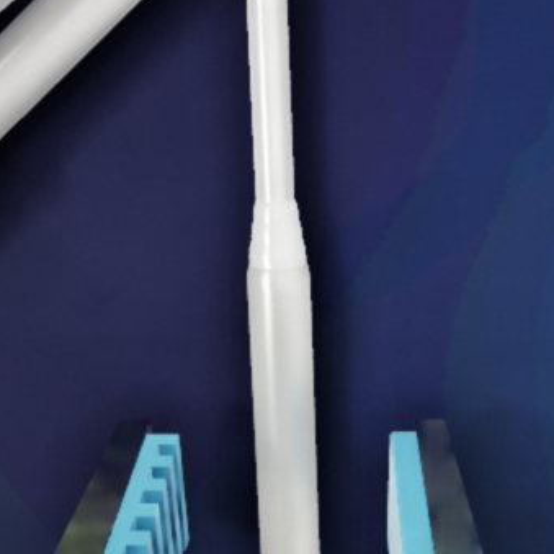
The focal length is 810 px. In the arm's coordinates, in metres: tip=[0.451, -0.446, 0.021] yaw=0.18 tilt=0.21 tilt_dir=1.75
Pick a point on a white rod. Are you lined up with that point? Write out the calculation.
White rod: pixel (277, 365)
Going straight down, the gripper lands at: (285, 468)
Gap right in the picture: about -0.001 m
Gap up in the picture: about 0.014 m
Picture right, in the arm's axes = (cos(yaw), sin(yaw)) = (cos(0.18), sin(0.18)) = (0.984, 0.179)
Picture up, in the arm's axes = (-sin(yaw), cos(yaw)) = (-0.179, 0.984)
Move = gap right * picture right + gap up * picture up = -0.001 * (0.984, 0.179) + 0.014 * (-0.179, 0.984) = (-0.003, 0.014) m
Target = tip + move = (0.451, -0.446) + (-0.003, 0.014) = (0.448, -0.432) m
Distance to move = sqrt((-0.003)^2 + 0.014^2) = 0.014 m
Lined up (within 0.02 m)? 0.014 < 0.02, so yes
